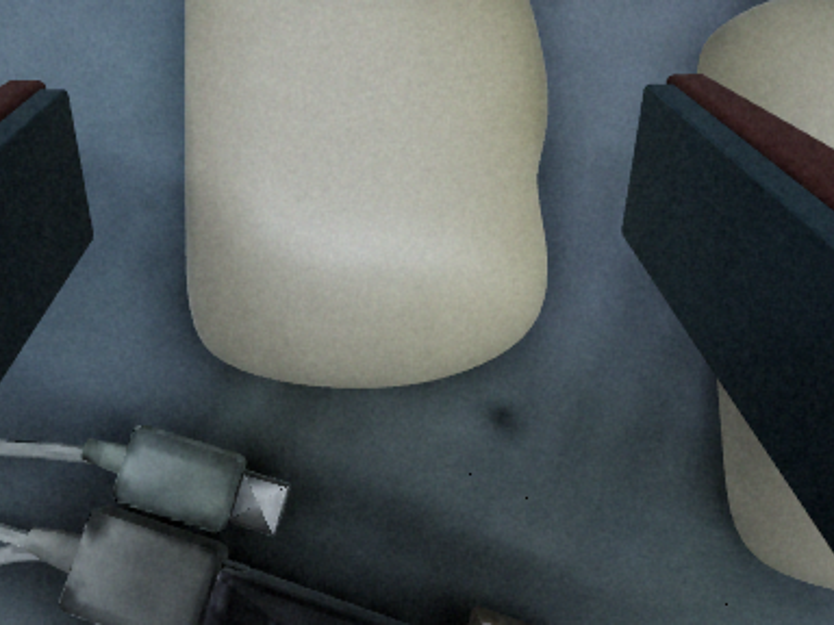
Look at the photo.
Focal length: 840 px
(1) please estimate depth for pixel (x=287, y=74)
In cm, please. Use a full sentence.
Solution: In this image, the depth of pixel (x=287, y=74) is roughly 12.5 centimetres.
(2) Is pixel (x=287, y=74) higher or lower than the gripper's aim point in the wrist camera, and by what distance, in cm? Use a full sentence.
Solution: In the eye-in-hand camera, the up/down gap between the gripper's aim and pixel (x=287, y=74) is 0.4 centimetres up.
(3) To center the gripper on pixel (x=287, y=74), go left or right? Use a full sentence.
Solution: Pixel (x=287, y=74) lies to the gripper's left.
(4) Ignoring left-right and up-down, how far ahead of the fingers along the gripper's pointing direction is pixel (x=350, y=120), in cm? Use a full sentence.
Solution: Along the gripper's pointing direction, pixel (x=350, y=120) lies ahead of the fingertips by 1.4 centimetres.
